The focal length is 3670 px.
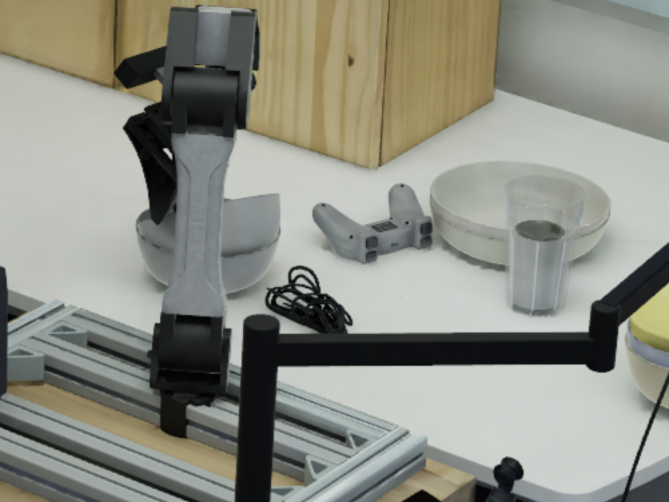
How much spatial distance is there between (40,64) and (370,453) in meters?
1.241

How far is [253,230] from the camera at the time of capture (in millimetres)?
4240

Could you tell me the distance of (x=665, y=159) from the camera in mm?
4730

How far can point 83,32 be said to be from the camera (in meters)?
4.826

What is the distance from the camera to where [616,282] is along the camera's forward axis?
4.391 meters

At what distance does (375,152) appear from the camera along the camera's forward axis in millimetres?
4640

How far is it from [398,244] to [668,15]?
56.6 centimetres

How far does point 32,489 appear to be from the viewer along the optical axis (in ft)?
12.376

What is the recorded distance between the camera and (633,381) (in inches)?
163.76

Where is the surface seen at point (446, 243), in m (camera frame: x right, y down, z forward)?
(0.136, -0.009, 4.463)

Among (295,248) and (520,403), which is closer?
(520,403)

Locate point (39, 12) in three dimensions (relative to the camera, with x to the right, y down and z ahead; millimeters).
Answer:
(-389, -314, 4857)

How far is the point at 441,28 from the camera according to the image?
469.5 centimetres

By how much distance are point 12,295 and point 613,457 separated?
759 mm

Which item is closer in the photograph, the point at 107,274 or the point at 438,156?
the point at 107,274

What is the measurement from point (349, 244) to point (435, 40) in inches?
16.22

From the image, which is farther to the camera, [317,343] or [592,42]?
[592,42]
